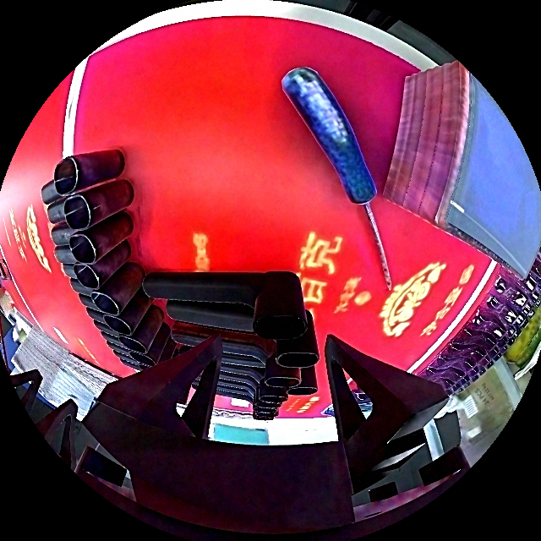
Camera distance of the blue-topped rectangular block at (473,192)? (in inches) 2.0 in
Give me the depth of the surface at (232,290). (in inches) 5.4 in
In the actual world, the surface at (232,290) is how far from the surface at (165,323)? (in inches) 4.3 in
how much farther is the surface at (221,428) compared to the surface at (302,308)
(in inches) 9.2 in
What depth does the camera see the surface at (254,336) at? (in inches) 7.2 in
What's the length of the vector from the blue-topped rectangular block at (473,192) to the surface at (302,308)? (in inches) 4.7 in
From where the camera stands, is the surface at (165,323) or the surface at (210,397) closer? the surface at (210,397)
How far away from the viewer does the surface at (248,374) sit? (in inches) 8.1 in
